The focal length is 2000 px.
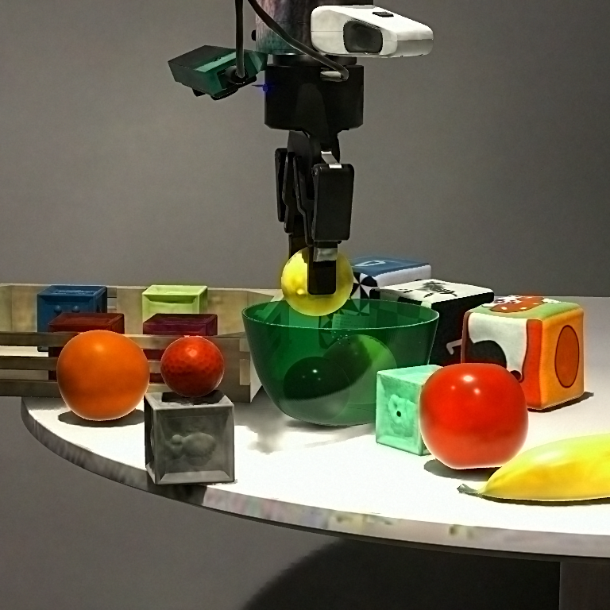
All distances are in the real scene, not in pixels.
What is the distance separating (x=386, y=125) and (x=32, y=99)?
0.423 m

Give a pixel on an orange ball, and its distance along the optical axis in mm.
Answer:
[84, 374], 1504 mm

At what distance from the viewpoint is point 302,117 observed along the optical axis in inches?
58.29

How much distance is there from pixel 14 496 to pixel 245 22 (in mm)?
593

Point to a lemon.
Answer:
(344,278)

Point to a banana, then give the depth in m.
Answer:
(552,471), 1.282 m

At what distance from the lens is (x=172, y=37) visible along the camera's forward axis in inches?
87.58

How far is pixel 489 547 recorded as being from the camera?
1239 mm

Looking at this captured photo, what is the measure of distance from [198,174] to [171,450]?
0.960 metres

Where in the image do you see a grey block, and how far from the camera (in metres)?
(174, 435), 1.329 metres

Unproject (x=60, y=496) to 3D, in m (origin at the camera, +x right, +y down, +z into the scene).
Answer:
(-0.276, 0.217, 2.254)

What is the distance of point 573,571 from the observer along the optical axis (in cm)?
171.4

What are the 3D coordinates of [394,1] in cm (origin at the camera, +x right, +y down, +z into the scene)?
(10.4, -35.1, 231.4)

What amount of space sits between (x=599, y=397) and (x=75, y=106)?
798mm

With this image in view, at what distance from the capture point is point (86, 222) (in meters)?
2.219

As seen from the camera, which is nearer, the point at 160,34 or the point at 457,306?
the point at 457,306

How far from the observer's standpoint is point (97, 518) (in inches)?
89.50

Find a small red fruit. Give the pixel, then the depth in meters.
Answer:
(183, 372), 1.338 meters

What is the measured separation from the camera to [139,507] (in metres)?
2.290

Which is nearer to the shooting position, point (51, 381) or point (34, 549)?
point (51, 381)

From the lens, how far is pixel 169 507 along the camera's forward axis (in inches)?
90.67
